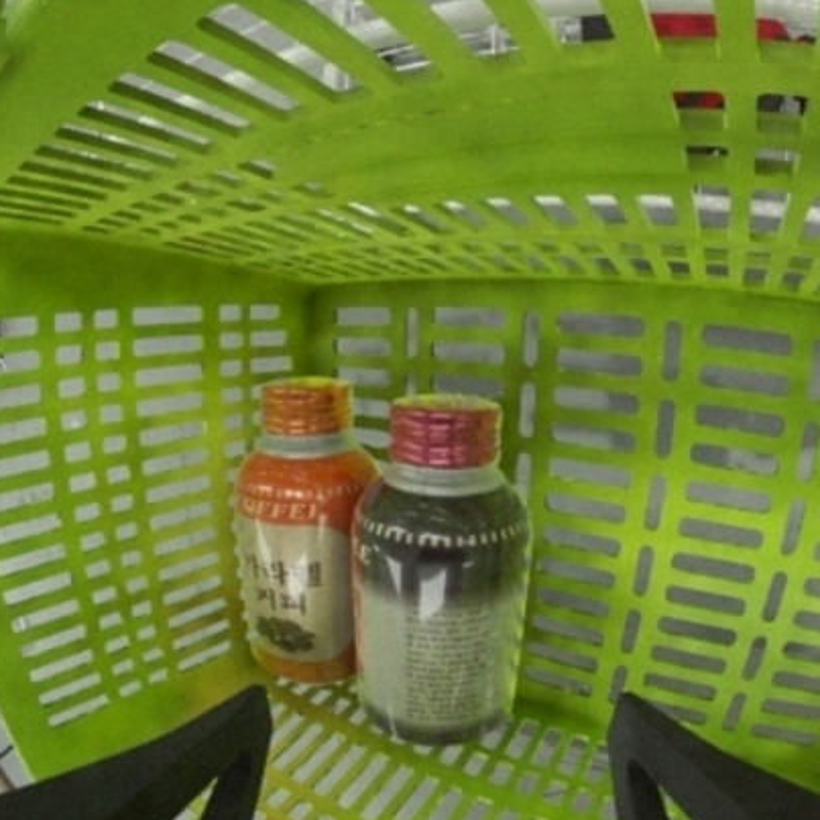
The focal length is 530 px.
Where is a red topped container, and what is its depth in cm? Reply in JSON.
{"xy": [448, 536], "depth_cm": 16.1}
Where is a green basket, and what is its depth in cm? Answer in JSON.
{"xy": [92, 5], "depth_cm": 3.5}
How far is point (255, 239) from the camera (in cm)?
15.6
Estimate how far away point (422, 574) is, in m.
0.16
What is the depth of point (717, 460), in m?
0.47
